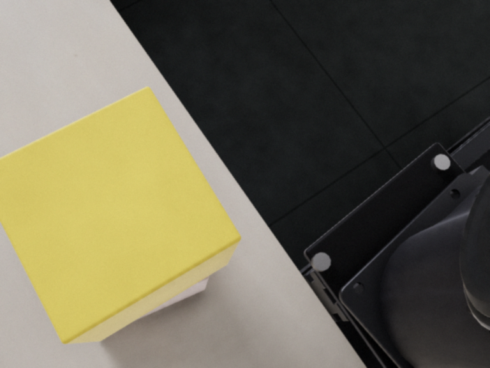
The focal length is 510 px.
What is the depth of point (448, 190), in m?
0.253
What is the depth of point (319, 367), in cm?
26.4
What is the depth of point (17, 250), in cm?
14.8
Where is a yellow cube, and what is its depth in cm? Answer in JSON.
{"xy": [90, 184], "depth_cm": 15.6}
